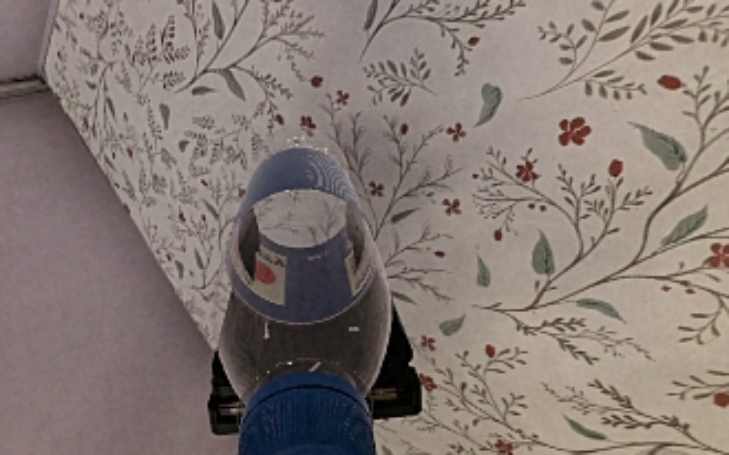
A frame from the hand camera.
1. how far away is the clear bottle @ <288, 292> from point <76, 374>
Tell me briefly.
~59.1 centimetres
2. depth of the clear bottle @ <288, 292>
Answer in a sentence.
I'd say 11.7 centimetres.
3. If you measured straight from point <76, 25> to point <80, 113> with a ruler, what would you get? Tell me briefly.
Approximately 13.1 centimetres.
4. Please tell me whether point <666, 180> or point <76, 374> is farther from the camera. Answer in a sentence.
My answer is point <76, 374>.
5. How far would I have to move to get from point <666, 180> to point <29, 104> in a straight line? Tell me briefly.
Just about 78.1 centimetres.
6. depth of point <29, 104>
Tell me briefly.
61.4 centimetres from the camera.
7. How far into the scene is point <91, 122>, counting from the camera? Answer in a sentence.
I'd say 56.9 centimetres.
